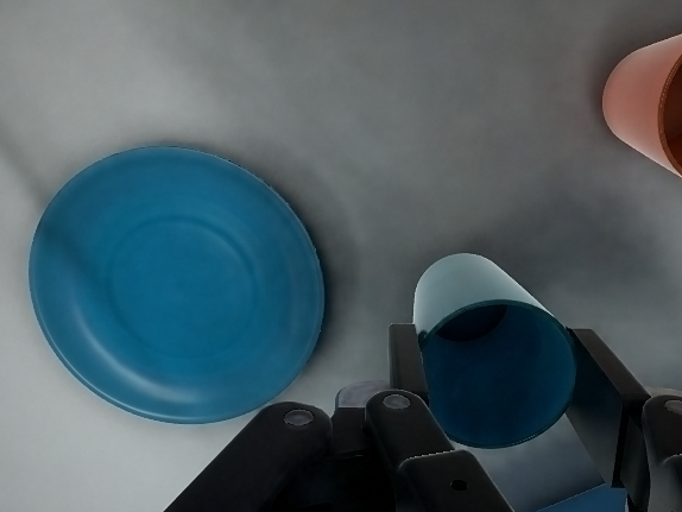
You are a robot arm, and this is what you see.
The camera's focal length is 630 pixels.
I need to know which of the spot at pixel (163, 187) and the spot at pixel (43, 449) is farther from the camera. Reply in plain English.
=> The spot at pixel (43, 449) is the more distant one.
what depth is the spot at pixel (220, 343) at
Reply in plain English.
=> It's 22 centimeters away.
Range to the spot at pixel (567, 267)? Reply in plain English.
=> About 21 centimeters from the camera.
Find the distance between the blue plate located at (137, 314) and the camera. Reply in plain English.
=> It's about 22 centimeters away.
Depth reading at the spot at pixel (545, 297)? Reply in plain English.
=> The depth is 22 centimeters.
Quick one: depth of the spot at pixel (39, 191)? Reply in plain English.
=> That's 21 centimeters.
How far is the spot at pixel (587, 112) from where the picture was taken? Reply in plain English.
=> 20 centimeters from the camera.
